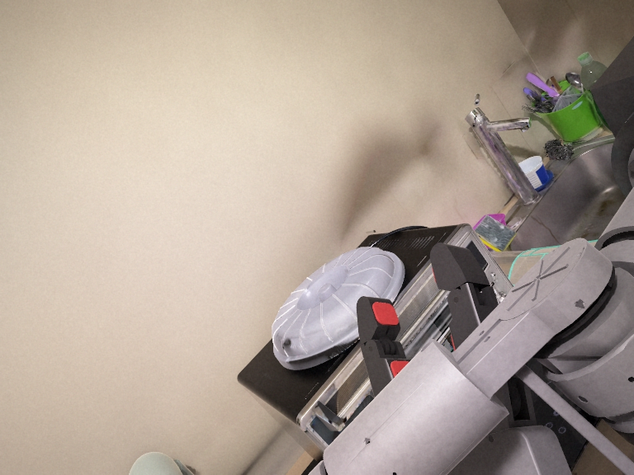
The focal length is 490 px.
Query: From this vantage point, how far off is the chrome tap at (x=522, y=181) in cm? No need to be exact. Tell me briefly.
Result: Somewhere near 138 cm.
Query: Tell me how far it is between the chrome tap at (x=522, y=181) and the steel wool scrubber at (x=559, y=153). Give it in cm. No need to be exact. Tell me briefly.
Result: 18 cm or so.
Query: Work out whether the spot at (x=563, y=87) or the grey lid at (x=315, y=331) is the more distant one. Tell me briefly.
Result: The spot at (x=563, y=87) is the more distant one.
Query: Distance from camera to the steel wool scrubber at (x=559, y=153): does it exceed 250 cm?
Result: no
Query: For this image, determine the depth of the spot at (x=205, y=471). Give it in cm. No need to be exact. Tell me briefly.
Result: Estimated at 104 cm.
